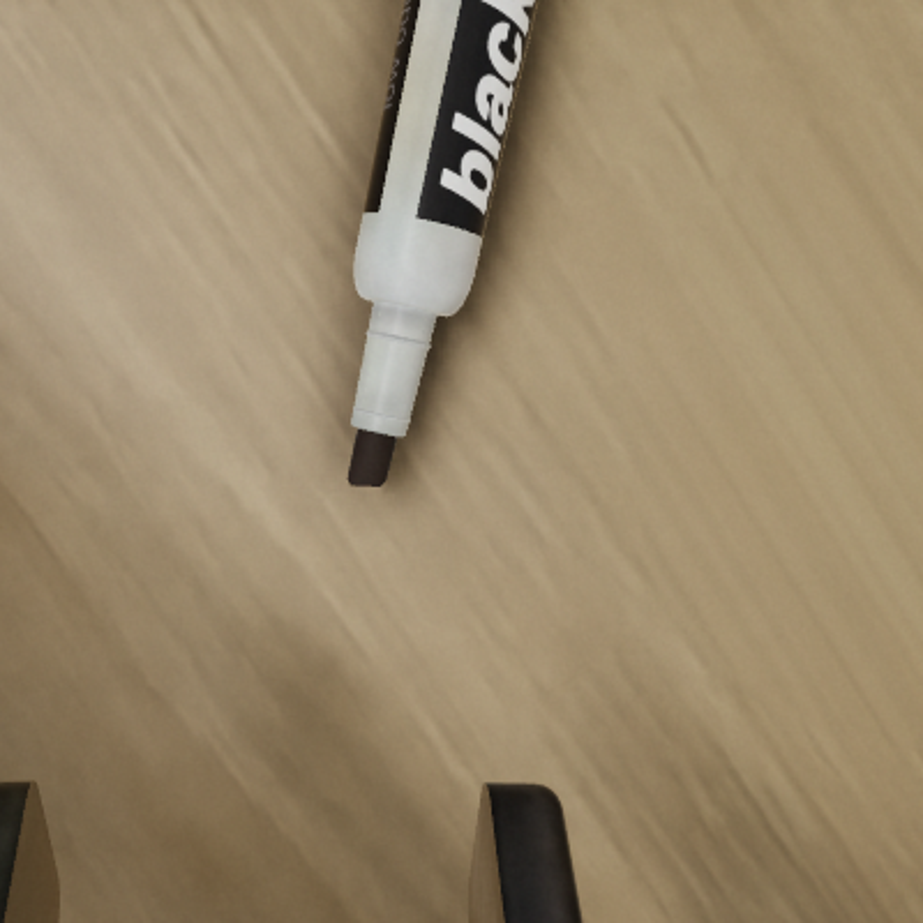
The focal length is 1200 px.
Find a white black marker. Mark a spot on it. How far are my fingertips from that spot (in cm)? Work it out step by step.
Where the fingertips would meet: at (259, 829), depth ≈ 11.2 cm
White black marker: at (478, 84), depth ≈ 16.0 cm
Forward = object depth − fingertip depth = 16.0 − 11.2 = 4.8 cm
Right of the fingertips ≈ 2.8 cm
Down from the fingertips ≈ -8.5 cm
Straight-line distance = √(forward² + right² + down²) = √(4.8² + 2.8² + (-8.5)²) = 10.2 cm
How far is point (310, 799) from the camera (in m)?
0.185
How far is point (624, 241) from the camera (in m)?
0.177
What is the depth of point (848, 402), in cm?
17.9
